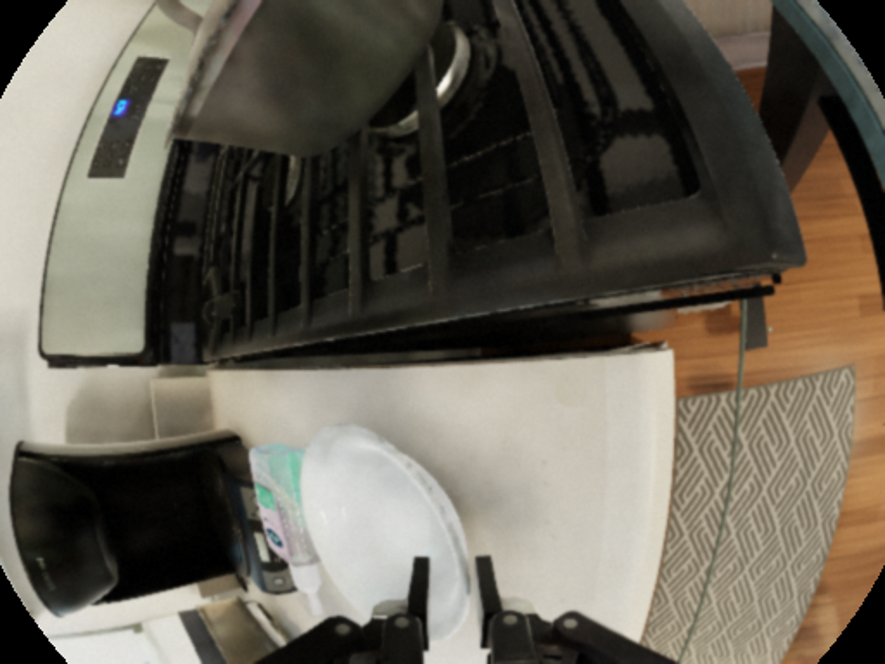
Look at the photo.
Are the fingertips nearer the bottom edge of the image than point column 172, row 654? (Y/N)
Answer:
N.
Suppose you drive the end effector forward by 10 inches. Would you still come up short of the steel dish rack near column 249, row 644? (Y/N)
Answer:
N.
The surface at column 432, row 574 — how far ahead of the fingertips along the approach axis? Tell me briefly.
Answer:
Something like 1.8 inches.
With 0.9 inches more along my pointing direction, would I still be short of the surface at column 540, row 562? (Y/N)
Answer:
N.
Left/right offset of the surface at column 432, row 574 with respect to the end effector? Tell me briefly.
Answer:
0.4 inches left or so.
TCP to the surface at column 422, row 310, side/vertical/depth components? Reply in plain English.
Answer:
0.5 inches left, 4.5 inches up and 0.3 inches forward to reach the surface at column 422, row 310.
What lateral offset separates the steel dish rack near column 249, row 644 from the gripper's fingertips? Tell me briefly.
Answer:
Close to 10.6 inches left.
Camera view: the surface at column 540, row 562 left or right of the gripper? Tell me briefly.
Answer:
My answer: right.
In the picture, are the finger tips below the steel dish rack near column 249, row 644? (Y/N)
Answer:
N.
